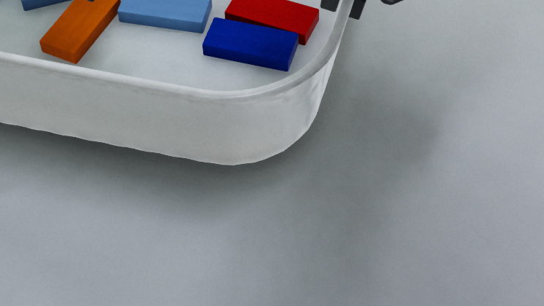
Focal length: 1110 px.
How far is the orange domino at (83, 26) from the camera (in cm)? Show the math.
True span ≈ 2.1 cm
Edge pixels: (64, 11), (97, 38)
Apparent span = sqrt((97 - 64)^2 + (38 - 11)^2) = 43 px
Depth = focal length * true span / apparent span = 1110 * 2.1 / 43 = 54.2 cm
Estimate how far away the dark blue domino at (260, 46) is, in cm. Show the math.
True span ≈ 4.3 cm
Edge pixels: (206, 35), (294, 53)
Apparent span = sqrt((294 - 206)^2 + (53 - 35)^2) = 90 px
Depth = focal length * true span / apparent span = 1110 * 4.3 / 90 = 53.0 cm
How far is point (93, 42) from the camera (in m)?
0.54
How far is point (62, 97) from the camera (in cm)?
47.1
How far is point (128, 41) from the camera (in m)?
0.54
